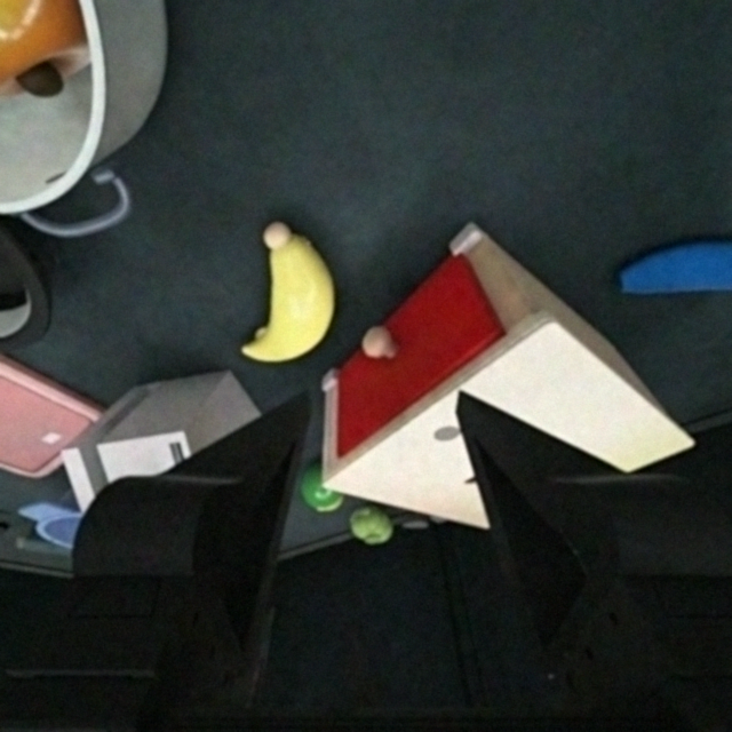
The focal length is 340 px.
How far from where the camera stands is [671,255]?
0.19 meters

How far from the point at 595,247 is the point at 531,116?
0.09 meters

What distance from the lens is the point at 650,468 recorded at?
0.40m

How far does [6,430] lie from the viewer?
10.88 inches

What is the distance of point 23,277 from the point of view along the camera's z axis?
0.494ft

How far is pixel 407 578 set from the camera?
491 millimetres

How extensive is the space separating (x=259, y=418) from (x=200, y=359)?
0.17 meters

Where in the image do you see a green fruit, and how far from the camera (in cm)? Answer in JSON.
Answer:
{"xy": [370, 525], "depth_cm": 41.4}

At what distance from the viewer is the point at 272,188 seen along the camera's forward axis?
0.540ft

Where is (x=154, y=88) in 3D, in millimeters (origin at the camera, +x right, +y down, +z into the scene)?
(-73, -97, 120)

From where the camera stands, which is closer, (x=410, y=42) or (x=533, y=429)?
(x=533, y=429)

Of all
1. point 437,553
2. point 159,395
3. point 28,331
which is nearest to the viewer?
point 28,331

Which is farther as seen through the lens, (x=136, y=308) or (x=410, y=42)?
(x=136, y=308)

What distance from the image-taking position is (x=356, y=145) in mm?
154

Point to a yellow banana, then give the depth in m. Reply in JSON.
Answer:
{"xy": [299, 269], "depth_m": 0.170}

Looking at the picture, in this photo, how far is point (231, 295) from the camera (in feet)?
0.68

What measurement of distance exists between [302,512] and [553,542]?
40.5cm

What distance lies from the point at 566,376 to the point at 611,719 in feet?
0.39

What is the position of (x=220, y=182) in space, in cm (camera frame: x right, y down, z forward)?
(-6.8, -8.6, 16.2)
